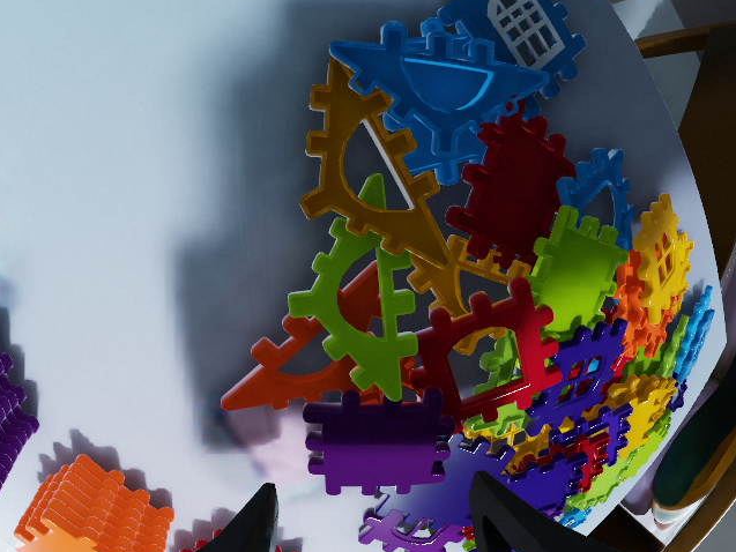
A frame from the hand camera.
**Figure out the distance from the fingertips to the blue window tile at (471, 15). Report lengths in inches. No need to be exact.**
approx 6 inches

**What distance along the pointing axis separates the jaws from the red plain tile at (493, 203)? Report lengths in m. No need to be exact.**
0.04 metres in the pointing direction.

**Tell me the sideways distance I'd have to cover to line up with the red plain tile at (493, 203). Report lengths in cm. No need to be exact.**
4 centimetres to the right, roughly.

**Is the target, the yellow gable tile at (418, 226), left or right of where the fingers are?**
Right!

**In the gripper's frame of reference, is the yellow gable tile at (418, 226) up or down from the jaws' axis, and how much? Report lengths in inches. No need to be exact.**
Move the gripper 3 inches up.

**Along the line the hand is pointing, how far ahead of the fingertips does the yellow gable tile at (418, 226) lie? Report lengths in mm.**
Roughly 27 millimetres ahead of the tips.

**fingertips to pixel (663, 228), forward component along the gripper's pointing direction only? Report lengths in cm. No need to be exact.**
About 6 centimetres.

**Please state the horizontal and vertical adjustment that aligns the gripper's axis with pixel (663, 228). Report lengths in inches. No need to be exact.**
The gripper should go 6 inches to the right and 3 inches up.

